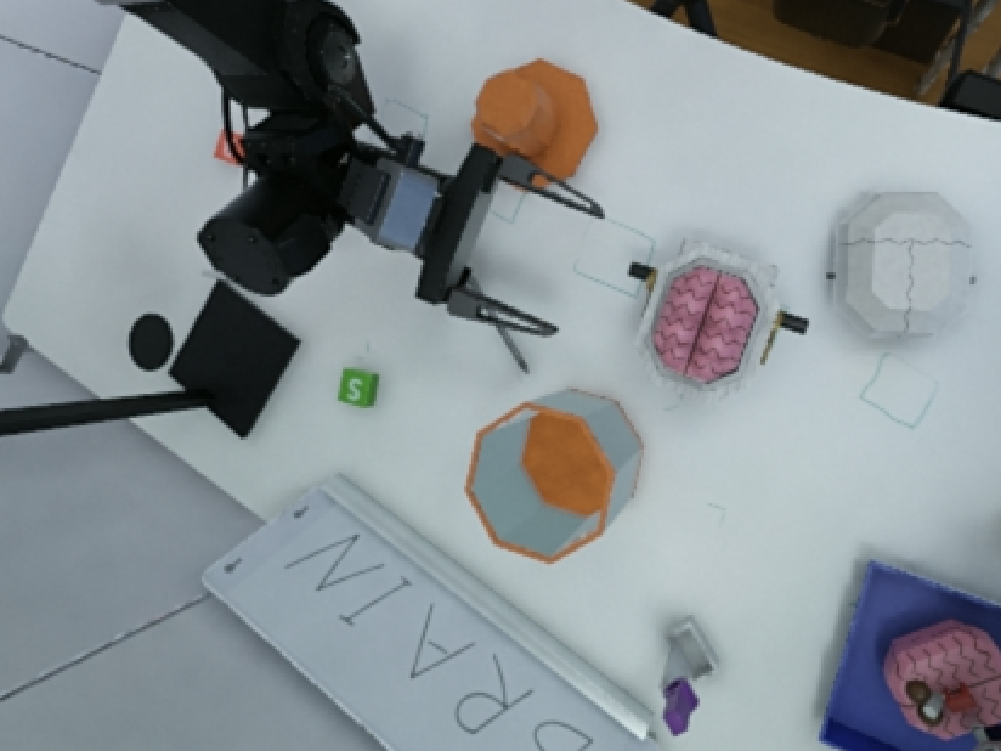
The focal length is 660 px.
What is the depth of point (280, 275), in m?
0.382
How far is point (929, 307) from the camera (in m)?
0.418
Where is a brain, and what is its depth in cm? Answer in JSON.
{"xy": [717, 317], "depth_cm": 40.8}
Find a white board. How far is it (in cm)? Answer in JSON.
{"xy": [392, 650], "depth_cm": 49.4}
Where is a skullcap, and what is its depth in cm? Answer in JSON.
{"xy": [895, 251], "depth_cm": 42.5}
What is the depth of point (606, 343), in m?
0.530
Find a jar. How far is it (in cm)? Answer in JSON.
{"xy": [528, 501], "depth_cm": 50.9}
